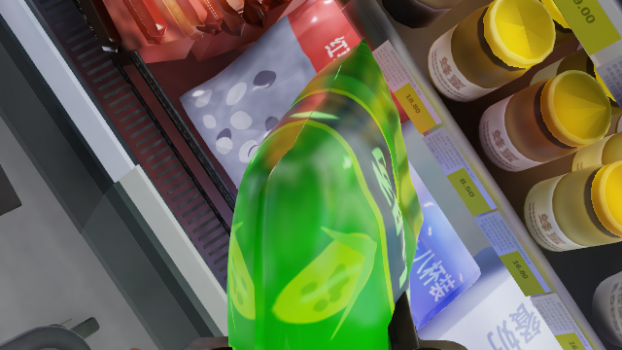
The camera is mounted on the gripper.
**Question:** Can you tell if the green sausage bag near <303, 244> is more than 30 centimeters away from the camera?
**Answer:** no

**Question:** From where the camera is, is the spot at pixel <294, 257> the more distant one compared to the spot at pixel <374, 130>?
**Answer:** no

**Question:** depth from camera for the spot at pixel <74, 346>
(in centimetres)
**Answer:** 55.5

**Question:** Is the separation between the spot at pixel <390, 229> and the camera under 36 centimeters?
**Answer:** yes

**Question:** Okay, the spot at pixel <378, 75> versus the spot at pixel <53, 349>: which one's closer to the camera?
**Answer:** spot at pixel <378, 75>

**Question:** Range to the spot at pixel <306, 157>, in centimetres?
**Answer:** 14.5

